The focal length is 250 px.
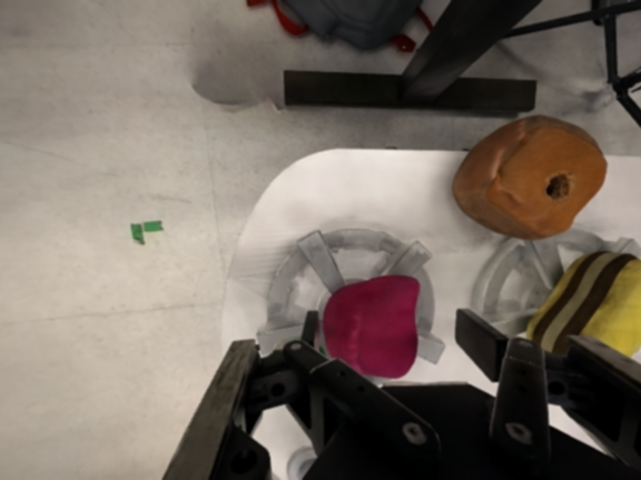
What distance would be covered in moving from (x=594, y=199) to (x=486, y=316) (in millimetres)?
139

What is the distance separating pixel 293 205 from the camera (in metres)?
0.191

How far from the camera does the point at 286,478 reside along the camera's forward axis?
21.9 cm

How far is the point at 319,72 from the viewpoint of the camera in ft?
1.837

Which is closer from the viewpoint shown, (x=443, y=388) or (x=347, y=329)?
(x=443, y=388)

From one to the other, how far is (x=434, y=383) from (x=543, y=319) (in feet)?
0.459

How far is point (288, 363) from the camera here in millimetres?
102

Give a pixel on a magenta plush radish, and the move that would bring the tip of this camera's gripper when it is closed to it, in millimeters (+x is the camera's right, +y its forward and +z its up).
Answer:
[374, 322], offset (-9, -19, 2)

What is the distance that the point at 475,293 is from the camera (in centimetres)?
20.6

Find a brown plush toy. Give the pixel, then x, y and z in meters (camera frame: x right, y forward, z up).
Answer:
[526,196], at (0.119, 0.140, 0.025)

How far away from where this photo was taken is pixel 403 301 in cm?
14.2

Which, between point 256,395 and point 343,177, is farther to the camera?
point 343,177

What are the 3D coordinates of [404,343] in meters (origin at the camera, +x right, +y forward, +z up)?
(0.048, 0.141, -0.059)

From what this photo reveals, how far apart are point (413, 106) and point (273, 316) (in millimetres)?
596

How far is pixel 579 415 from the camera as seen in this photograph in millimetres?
92

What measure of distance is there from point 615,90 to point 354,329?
0.932 m

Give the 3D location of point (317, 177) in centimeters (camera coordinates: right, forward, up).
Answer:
(-0.2, 19.0, 4.7)

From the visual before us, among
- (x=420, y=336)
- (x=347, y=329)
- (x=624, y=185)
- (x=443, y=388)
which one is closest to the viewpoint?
(x=443, y=388)

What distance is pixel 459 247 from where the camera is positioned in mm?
202
